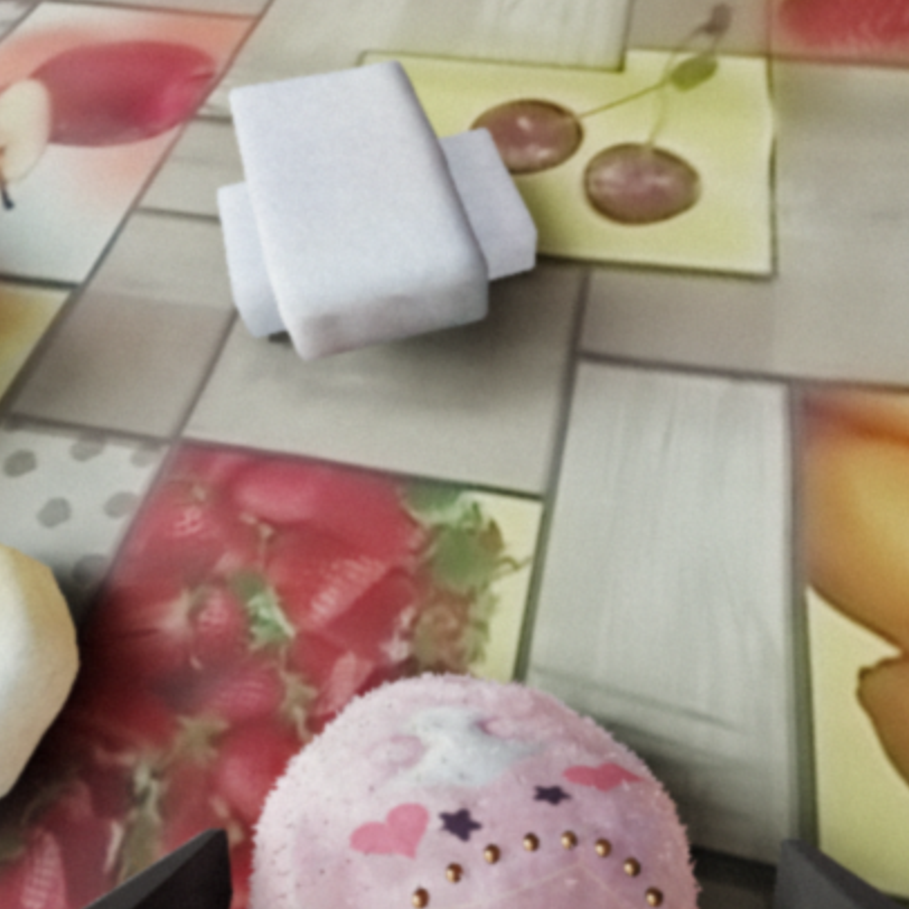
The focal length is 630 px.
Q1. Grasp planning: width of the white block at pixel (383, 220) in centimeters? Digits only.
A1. 5.2

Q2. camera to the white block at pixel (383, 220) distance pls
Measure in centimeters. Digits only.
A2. 15.7

